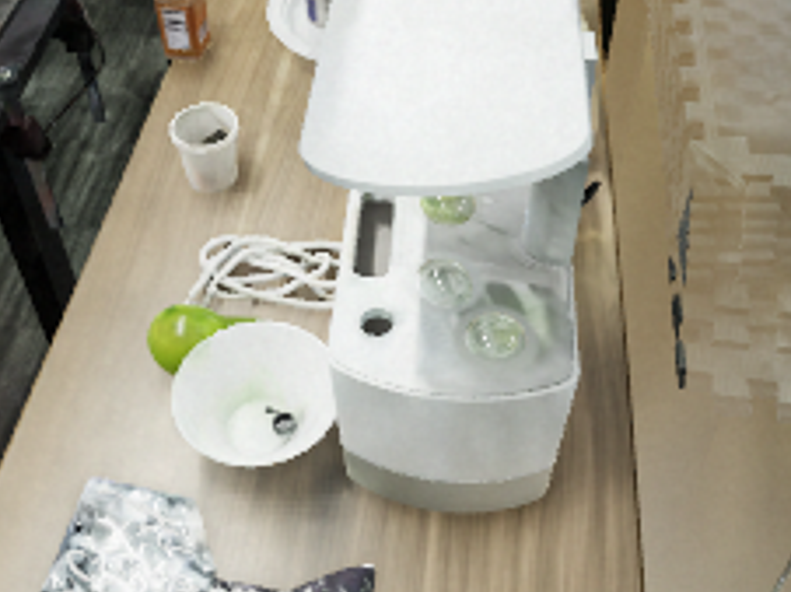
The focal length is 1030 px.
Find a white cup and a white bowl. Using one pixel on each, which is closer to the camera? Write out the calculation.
White cup: at (190, 127), depth ~ 96.0 cm
White bowl: at (274, 369), depth ~ 77.8 cm
Comparison: 77.8 < 96.0
Closer to the camera: white bowl
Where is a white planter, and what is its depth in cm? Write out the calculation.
Pixel: (421, 331)
Edges: (336, 296), (566, 287)
Apparent size = sqrt((566 - 336)**2 + (296 - 287)**2) = 230 px
Real size ~ 14.8 cm
Distance = focal length * real size / apparent size = 1030 * 14.8 / 230 = 66.3 cm
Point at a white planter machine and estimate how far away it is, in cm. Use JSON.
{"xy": [428, 110], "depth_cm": 54.5}
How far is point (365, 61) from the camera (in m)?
0.589
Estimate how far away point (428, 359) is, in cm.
62.9
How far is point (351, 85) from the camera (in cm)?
57.4
